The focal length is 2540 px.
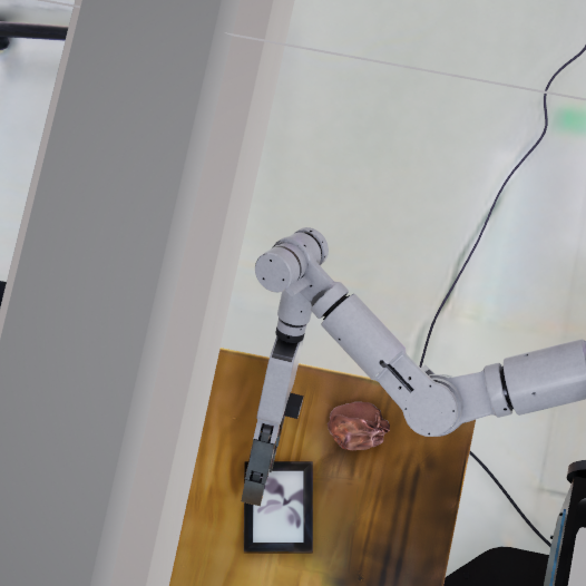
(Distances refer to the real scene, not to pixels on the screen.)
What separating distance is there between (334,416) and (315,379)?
0.10m

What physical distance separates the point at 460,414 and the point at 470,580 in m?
0.83

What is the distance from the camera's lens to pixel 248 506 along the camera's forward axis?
4282 millimetres

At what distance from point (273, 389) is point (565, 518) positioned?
0.58 metres

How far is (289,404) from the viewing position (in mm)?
4151

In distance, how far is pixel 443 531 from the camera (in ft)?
14.05

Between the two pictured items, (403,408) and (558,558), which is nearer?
(558,558)

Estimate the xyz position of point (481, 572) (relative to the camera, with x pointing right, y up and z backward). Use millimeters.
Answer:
(352, -521, -4740)

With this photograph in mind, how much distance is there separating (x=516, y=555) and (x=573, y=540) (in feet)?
4.00

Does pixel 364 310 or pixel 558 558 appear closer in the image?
pixel 558 558

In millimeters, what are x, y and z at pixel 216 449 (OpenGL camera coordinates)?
(-130, -267, -4328)

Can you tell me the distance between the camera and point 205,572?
4.26 m

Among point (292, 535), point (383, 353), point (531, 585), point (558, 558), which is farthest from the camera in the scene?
point (531, 585)

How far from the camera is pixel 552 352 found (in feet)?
12.96

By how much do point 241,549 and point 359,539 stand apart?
0.655 feet

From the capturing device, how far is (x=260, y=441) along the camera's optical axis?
4131 mm

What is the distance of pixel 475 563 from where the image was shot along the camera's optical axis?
4.75 metres

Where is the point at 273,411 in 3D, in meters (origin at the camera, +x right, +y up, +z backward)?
(-0.031, -0.191, -4.094)

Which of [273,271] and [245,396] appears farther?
[245,396]

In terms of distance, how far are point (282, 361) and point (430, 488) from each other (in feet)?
1.38

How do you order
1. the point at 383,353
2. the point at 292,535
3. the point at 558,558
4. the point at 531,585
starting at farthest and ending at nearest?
the point at 531,585
the point at 292,535
the point at 383,353
the point at 558,558

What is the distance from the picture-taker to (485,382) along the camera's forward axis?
399.0 centimetres

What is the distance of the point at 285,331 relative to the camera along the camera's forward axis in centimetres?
408.6
